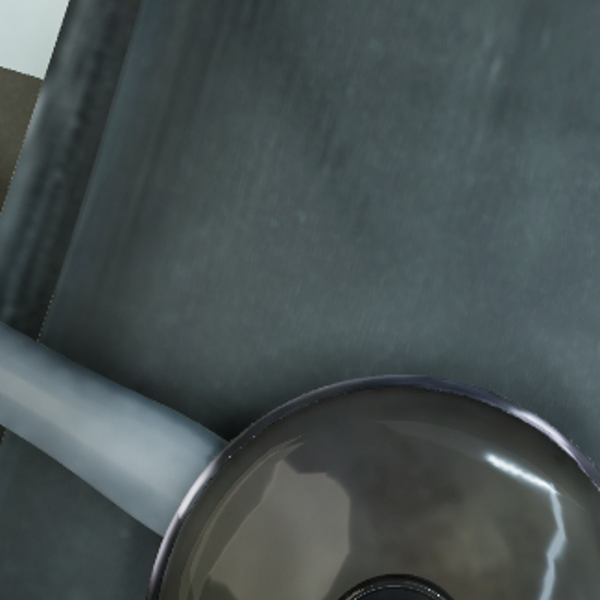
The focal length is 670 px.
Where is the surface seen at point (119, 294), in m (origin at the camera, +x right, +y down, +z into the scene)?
(-0.051, -0.002, 0.208)

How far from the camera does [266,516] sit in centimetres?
15.9

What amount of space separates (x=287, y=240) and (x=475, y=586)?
10.5cm

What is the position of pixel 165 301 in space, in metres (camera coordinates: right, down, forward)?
(-0.038, 0.000, 0.206)

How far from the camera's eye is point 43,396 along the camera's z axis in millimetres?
177

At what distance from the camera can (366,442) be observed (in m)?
0.16

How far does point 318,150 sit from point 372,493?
0.10m

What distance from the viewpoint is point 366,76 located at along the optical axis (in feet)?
0.65

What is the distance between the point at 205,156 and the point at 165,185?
0.01 metres

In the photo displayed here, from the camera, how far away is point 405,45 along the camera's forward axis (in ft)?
0.64

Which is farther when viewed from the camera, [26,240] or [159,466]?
[26,240]

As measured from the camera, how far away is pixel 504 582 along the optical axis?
14.6cm

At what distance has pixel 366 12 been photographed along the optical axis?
198mm

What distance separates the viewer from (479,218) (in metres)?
0.19

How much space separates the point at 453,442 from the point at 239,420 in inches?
2.81

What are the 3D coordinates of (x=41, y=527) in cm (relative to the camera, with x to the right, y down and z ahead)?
(-7.1, 6.4, 21.0)

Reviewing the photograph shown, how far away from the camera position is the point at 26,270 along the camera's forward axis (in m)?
0.21

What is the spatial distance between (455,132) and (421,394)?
8.2 centimetres

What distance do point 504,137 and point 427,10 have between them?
0.04 m
